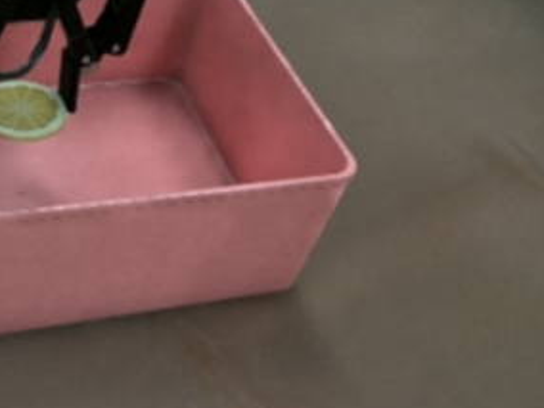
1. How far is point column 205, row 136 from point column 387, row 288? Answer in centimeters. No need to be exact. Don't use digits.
Seventeen centimetres
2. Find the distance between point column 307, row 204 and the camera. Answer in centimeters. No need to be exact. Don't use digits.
Fifty-eight centimetres
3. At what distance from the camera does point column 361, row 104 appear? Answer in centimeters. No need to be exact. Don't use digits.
Eighty-two centimetres
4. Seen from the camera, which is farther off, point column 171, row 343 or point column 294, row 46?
Point column 294, row 46
